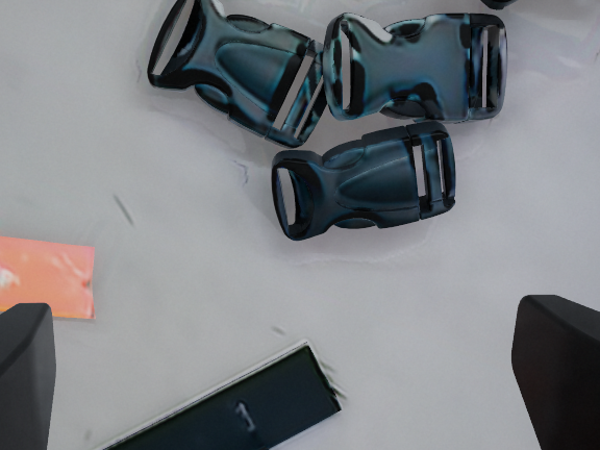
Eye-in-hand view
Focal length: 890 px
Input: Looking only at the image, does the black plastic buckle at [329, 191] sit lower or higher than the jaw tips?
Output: Higher
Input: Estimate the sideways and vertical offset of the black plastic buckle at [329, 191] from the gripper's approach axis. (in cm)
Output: Right 2.4 cm / down 1.9 cm
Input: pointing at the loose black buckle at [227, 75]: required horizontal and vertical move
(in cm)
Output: Left 0.1 cm / up 0.7 cm
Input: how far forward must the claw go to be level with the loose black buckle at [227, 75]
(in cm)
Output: 12.4 cm
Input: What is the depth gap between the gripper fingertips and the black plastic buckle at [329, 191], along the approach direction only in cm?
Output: 10.8 cm
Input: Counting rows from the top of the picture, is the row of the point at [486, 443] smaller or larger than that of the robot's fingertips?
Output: Larger
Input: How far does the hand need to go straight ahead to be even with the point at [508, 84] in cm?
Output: 13.2 cm
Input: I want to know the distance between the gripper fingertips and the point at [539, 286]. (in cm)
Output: 15.0 cm
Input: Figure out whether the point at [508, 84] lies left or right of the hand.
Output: Right
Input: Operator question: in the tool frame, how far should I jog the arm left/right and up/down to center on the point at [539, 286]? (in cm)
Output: Right 8.3 cm / down 4.9 cm
